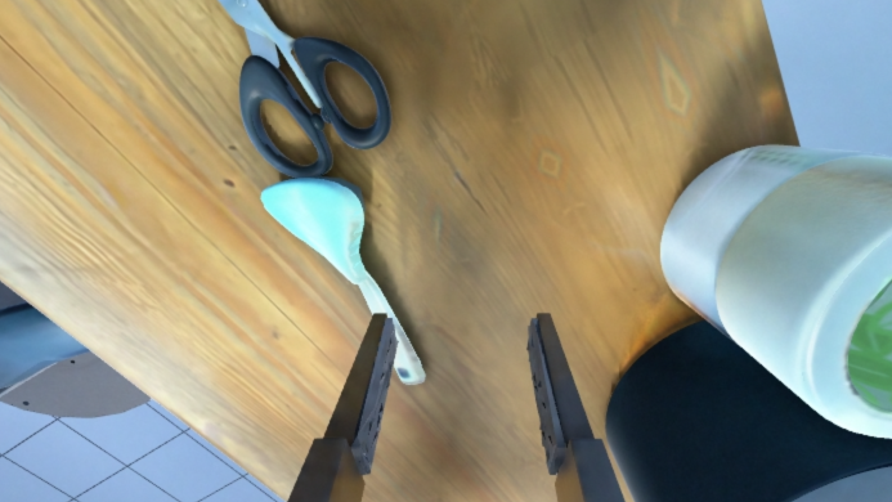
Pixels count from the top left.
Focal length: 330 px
Measured from the fingertips, the utensil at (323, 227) is 8.8 cm away.
The lateral offset of the black handled scissors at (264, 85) from the gripper fingertips is 9.0 cm to the left.
Among the white roll at (736, 178) and point (334, 45), the end effector's fingertips are closer to point (334, 45).
Only counting the approach direction, the black handled scissors are forward of the fingertip plane by 8.3 cm.
